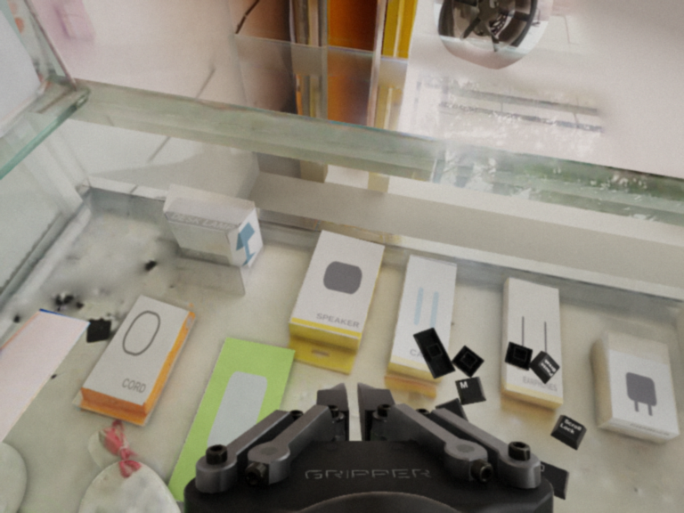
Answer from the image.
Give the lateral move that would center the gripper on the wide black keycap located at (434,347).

68 mm to the right.

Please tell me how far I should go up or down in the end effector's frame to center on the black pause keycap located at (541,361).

14 mm down.

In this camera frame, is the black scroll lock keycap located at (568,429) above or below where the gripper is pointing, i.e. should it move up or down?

Down.

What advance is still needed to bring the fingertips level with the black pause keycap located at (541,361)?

About 95 mm.

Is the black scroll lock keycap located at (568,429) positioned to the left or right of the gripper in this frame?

Right.

